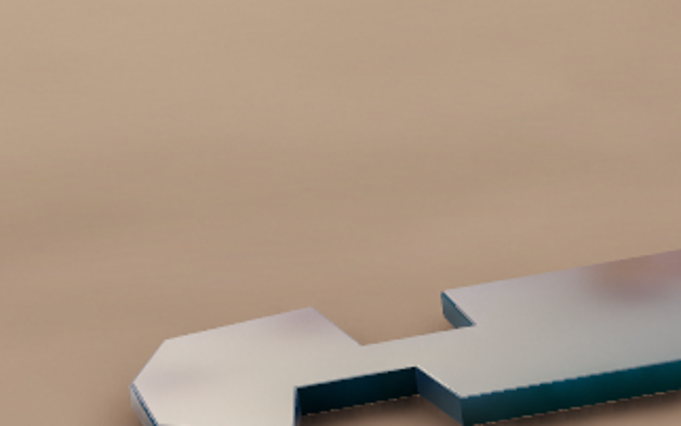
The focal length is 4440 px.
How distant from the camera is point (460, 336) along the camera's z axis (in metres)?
0.406

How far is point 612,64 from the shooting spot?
49.7 cm

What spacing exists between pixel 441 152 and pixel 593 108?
19 millimetres

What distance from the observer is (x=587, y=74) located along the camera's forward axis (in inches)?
19.45

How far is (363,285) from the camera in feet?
1.425

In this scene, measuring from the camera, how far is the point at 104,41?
532 mm

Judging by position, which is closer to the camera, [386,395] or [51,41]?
[386,395]

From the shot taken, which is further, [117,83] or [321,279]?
[117,83]

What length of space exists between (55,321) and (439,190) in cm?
4.7

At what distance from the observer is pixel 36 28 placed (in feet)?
1.775

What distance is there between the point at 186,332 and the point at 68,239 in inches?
1.41

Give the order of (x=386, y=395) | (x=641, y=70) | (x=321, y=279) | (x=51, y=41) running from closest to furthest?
(x=386, y=395) < (x=321, y=279) < (x=641, y=70) < (x=51, y=41)

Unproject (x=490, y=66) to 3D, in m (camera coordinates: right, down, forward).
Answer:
(0.017, -0.017, 0.502)

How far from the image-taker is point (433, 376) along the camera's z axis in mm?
397

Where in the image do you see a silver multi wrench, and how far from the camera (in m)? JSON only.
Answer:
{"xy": [496, 374], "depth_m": 0.395}

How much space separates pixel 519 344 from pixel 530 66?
102 mm

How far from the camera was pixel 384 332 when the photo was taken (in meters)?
0.421

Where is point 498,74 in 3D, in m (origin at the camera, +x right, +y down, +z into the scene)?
(0.018, -0.016, 0.498)
